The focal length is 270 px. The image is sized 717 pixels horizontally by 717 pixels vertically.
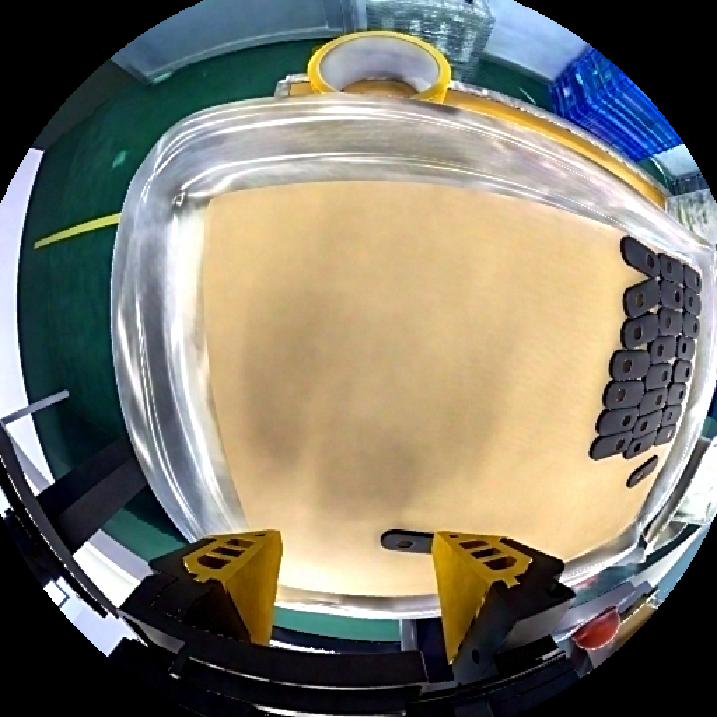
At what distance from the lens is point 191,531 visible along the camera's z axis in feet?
0.482

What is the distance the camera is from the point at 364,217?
0.367ft

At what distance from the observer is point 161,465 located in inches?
5.28

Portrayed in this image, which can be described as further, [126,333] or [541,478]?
[541,478]

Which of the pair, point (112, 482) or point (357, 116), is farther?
point (112, 482)

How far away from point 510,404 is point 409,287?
8.2cm

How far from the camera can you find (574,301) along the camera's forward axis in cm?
11.2

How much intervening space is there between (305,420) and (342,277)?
2.92 inches

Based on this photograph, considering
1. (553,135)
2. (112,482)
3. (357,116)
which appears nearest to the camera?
(357,116)

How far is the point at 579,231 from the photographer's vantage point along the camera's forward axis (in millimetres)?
102

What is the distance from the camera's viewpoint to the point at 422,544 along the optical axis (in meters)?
0.147

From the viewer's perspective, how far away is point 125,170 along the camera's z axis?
785mm

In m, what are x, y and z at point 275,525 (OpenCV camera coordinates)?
(-0.058, 0.117, 0.157)

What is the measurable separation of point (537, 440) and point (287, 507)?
16.1 centimetres

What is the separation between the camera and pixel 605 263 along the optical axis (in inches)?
4.11

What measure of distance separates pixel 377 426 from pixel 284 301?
77 mm

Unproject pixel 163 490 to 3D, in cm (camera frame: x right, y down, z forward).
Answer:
(-13.8, 9.3, 13.8)
